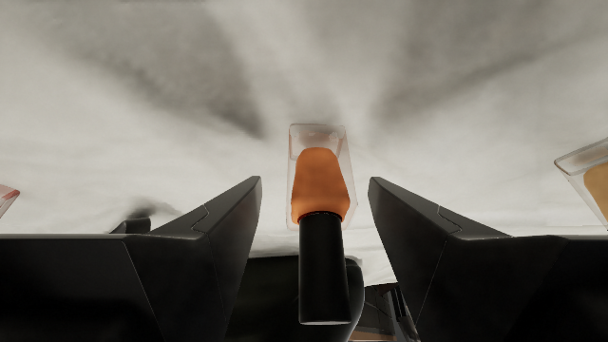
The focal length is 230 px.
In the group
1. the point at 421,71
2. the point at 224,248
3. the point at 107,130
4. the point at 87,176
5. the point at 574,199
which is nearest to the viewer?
the point at 224,248

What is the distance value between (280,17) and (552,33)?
92 mm

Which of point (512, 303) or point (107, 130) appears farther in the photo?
point (107, 130)

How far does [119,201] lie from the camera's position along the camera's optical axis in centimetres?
17.6

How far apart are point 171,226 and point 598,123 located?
0.186 m

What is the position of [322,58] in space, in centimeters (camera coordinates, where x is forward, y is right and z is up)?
(8.7, 0.7, 4.2)

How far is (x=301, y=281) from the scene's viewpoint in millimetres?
79

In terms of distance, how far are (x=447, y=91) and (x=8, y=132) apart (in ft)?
0.668

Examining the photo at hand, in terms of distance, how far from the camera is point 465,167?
0.142 meters

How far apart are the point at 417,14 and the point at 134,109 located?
0.116 m

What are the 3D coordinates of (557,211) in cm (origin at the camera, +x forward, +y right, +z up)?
(19.3, 20.8, -3.3)

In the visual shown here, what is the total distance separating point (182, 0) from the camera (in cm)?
7.3

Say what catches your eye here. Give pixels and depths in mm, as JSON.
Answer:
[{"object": "light orange nail polish", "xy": [313, 180], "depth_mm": 91}]

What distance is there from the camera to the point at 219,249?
6.4cm

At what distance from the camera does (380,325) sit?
1675mm

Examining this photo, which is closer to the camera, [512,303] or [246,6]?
[512,303]

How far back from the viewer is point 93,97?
10.0 centimetres

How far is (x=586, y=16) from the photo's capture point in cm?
7.6
